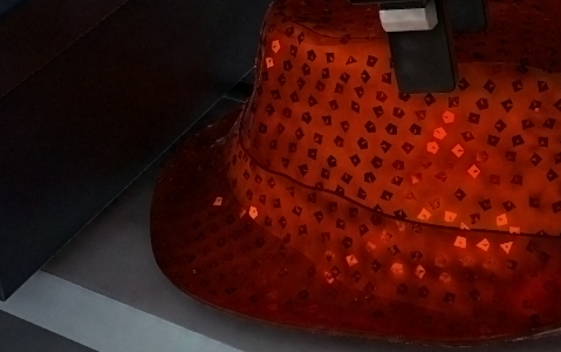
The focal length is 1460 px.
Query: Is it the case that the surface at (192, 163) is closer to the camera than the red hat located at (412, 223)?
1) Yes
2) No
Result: 2
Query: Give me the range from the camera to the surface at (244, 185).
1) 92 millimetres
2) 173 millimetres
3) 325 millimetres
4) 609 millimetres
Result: 4
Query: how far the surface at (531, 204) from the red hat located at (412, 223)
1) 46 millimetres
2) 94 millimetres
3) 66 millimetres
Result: 1
